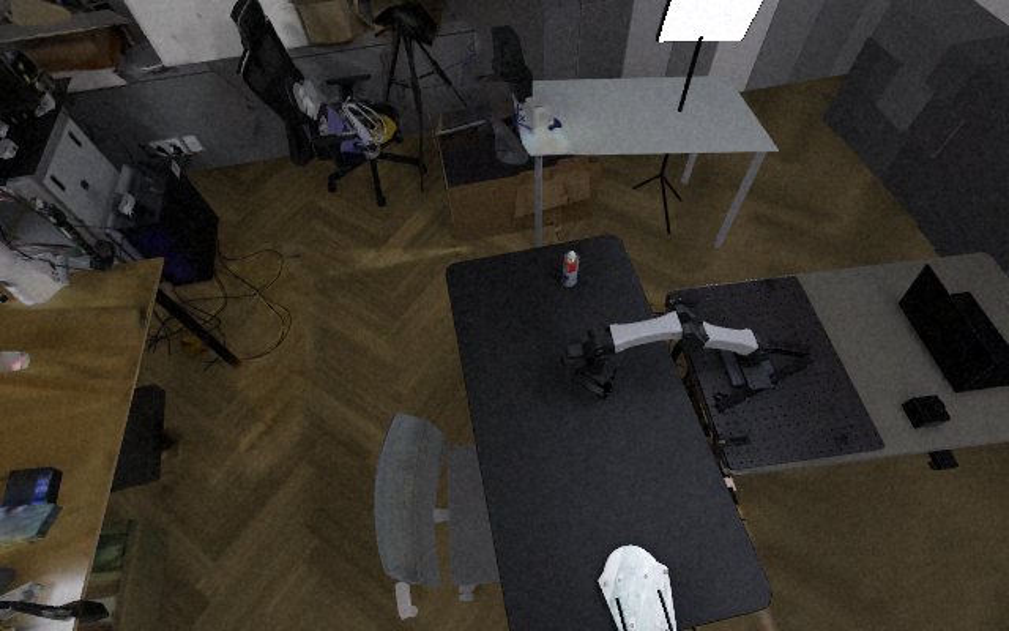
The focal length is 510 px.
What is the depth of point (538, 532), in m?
1.433
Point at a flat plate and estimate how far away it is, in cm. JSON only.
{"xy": [629, 586], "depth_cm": 133.5}
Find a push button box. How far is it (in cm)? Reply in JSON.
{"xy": [916, 412], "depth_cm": 152.3}
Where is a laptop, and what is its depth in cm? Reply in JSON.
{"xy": [924, 306], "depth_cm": 163.4}
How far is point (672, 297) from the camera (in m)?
1.804
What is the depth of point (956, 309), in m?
1.492
